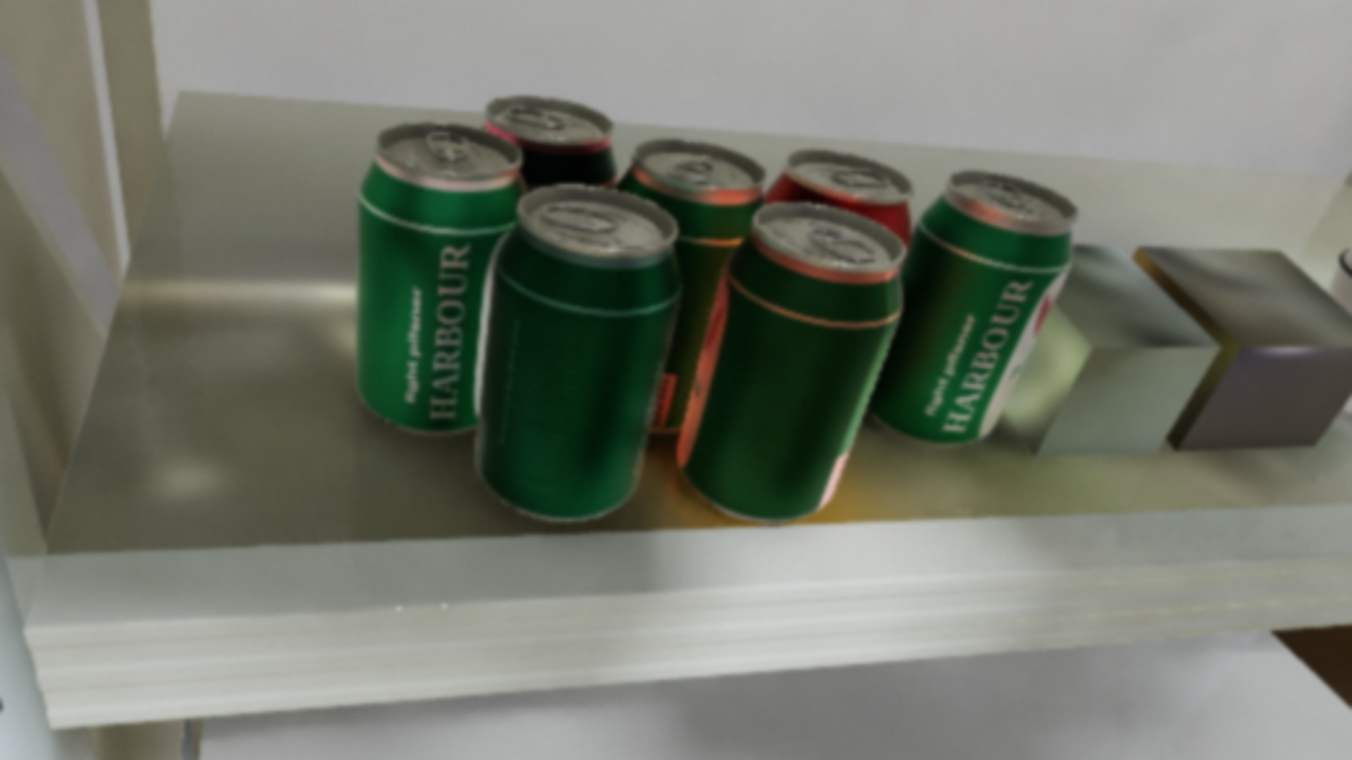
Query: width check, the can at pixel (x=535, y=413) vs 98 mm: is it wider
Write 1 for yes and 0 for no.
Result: 0
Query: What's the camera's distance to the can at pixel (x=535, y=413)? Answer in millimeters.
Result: Approximately 337 mm.
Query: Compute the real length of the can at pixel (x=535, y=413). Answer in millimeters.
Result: Approximately 122 mm.
